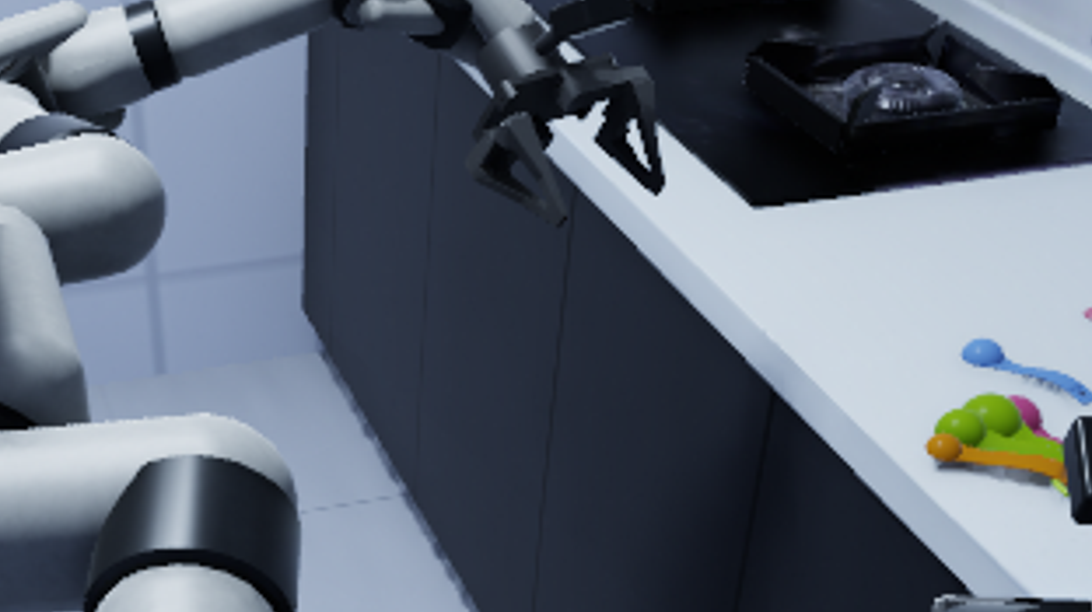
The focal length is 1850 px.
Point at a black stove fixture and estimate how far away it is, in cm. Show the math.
Position in the image: (775, 61)
Endpoints: (766, 103), (1021, 72)
Apparent size = sqrt((1021 - 766)^2 + (103 - 72)^2) = 257 px
Actual size ≈ 24.2 cm
Distance = focal length * actual size / apparent size = 1850 * 24.2 / 257 = 174.2 cm
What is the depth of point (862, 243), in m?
1.613
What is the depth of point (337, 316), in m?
2.822
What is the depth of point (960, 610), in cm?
64.3
